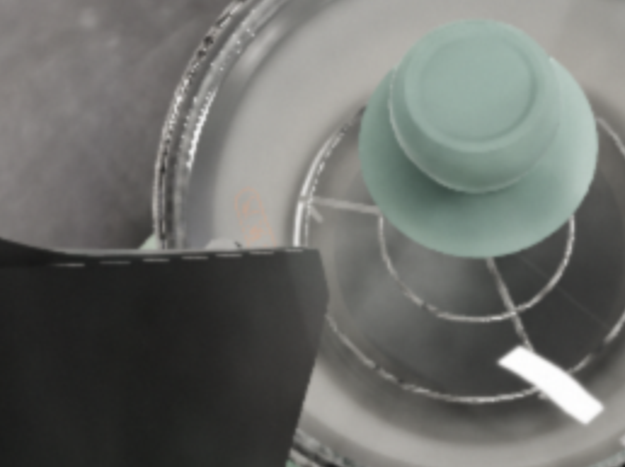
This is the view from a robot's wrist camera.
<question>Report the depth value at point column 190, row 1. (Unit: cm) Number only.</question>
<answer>35.4</answer>
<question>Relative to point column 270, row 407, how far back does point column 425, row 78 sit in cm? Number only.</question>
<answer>2.4</answer>
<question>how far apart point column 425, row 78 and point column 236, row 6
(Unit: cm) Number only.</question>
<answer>7.9</answer>
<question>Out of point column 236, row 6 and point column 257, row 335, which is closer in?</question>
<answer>point column 257, row 335</answer>
